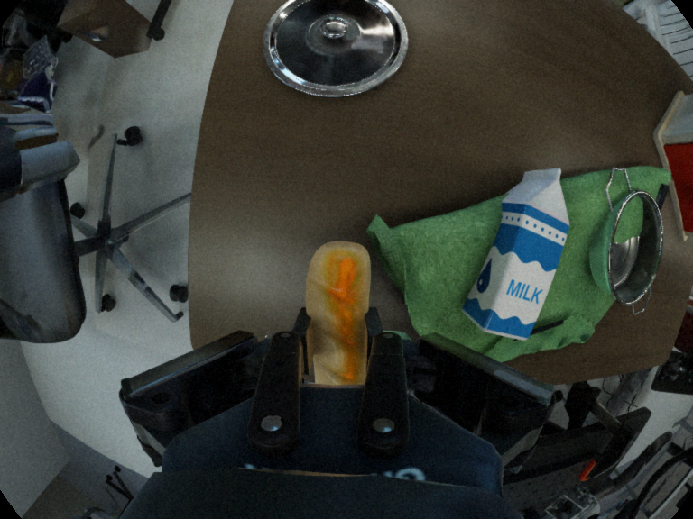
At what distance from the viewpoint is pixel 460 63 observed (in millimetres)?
157

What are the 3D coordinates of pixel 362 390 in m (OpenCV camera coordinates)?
(0.005, 0.039, 0.080)

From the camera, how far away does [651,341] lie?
208 millimetres

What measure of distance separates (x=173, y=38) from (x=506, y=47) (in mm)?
1192

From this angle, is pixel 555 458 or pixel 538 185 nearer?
pixel 538 185

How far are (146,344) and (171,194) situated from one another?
66.3 centimetres

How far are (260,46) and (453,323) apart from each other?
23.4 cm

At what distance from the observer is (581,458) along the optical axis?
209mm

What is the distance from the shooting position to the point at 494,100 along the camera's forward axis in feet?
0.532

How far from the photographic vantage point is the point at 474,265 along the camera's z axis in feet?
0.544

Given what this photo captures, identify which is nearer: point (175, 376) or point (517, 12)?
point (175, 376)

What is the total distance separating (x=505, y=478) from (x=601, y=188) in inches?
11.43

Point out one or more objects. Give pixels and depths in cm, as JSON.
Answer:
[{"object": "metal pot", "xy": [609, 259], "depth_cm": 14.8}, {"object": "grey office chair", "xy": [31, 233], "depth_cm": 35.1}, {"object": "silver pot lid", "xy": [323, 40], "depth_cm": 15.0}]

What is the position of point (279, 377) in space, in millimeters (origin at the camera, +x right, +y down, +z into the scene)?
(-19, 33, 75)

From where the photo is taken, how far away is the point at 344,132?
0.168 m

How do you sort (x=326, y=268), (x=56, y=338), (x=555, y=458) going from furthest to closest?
(x=56, y=338)
(x=555, y=458)
(x=326, y=268)

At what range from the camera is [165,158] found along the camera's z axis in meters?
0.834

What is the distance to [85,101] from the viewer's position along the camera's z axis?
2.481 ft
